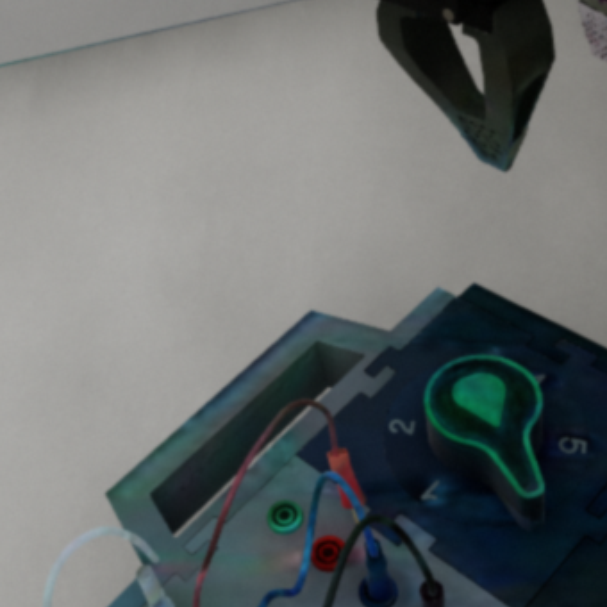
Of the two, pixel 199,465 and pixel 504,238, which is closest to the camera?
pixel 199,465
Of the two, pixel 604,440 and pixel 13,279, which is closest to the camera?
pixel 604,440
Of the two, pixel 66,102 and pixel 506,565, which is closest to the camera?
pixel 506,565
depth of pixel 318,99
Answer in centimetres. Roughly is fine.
72
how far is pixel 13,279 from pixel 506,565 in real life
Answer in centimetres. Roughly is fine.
37
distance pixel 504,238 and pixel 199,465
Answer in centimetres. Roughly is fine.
24
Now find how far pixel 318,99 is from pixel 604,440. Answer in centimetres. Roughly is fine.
36
